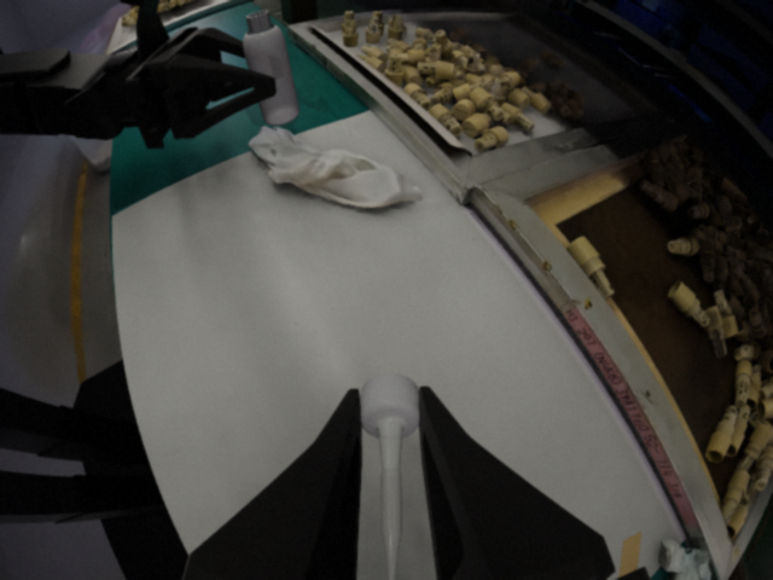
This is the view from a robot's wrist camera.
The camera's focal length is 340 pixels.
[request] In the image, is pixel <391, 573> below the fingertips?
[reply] yes
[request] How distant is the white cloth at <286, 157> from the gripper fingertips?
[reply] approximately 22.2 centimetres
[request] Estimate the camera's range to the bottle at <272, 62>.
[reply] approximately 19.0 centimetres
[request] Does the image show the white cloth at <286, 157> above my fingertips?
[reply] yes
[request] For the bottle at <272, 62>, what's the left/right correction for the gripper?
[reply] left: 7.5 centimetres
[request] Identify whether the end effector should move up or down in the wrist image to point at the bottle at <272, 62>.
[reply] up
